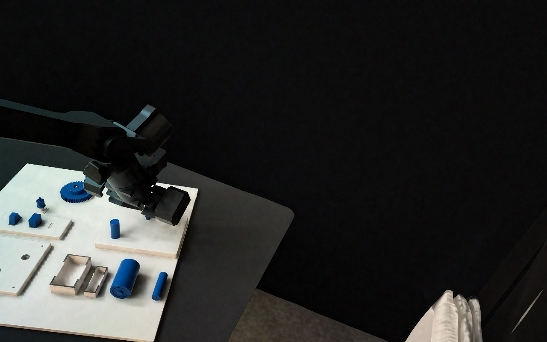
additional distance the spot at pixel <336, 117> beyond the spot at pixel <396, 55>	18.2cm
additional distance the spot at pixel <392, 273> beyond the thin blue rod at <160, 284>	80.1cm
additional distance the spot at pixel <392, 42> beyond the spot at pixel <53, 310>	38.4cm
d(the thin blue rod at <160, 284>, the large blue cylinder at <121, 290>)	6.3cm
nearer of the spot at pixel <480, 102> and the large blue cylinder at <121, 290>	The large blue cylinder at <121, 290>
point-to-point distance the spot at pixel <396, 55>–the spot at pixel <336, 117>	25.9cm
